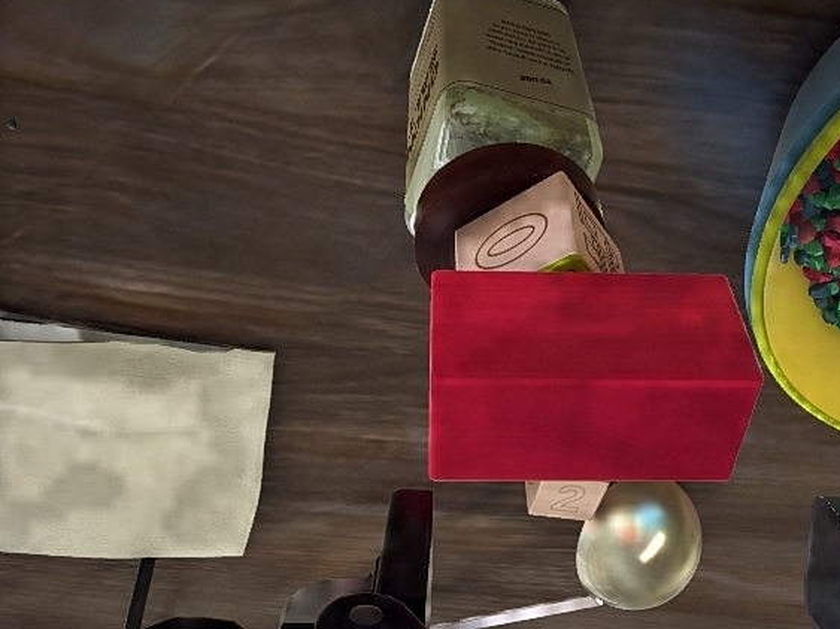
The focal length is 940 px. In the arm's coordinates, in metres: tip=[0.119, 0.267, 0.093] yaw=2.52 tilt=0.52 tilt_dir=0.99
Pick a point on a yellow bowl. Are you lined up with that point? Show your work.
Yellow bowl: pixel (831, 377)
Spot straight below the gripper: (600, 468)
Gap right in the image ~ 0.105 m
Gap up in the image ~ -0.083 m (measured in the arm's xy plane; from this camera angle, the point appears above the landing spot)
Image right, in the arm's axes = (cos(yaw), sin(yaw)) = (cos(2.52), sin(2.52)) = (-0.813, 0.582)
Image up, in the arm's axes = (-sin(yaw), cos(yaw)) = (-0.582, -0.813)
Move = gap right * image right + gap up * image up = 0.105 * (-0.813, 0.582) + (-0.083) * (-0.582, -0.813) = (-0.037, 0.129) m
New position = tip + move = (0.119, 0.267) + (-0.037, 0.129) = (0.082, 0.396) m
Length of the move = sqrt((-0.037)**2 + 0.129**2) = 0.134 m
Lined up (within 0.02 m)? 0.134 >= 0.02, so no
